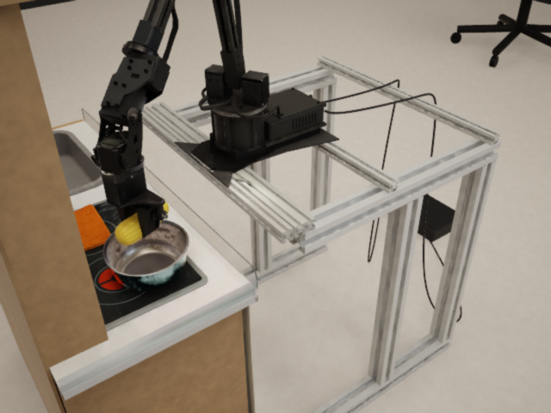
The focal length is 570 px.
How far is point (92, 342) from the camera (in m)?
0.690
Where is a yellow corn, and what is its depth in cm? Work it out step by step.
Pixel: (126, 237)
Opposite edges: (117, 239), (139, 225)
Apparent size = sqrt((139 - 117)^2 + (239 - 225)^2) = 26 px
True size ≈ 3.3 cm
Distance = focal length * true size / apparent size = 570 * 3.3 / 26 = 72.3 cm
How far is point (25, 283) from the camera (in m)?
0.597
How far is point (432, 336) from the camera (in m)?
1.340
